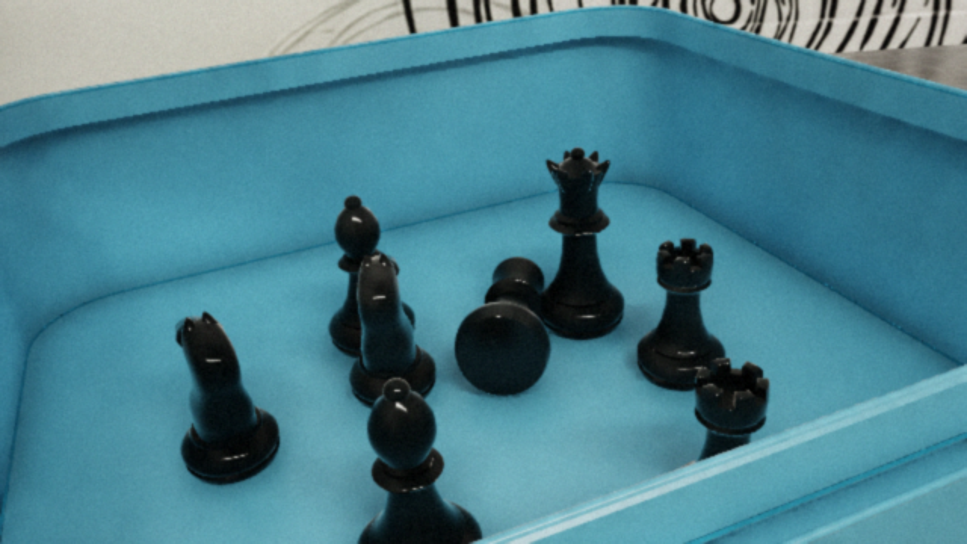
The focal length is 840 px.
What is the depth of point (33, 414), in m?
0.181
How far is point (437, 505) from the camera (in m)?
0.127
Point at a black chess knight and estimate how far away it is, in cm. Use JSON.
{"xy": [221, 448], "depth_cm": 15.4}
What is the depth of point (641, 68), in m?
0.250
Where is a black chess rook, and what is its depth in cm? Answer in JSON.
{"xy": [719, 393], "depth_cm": 12.4}
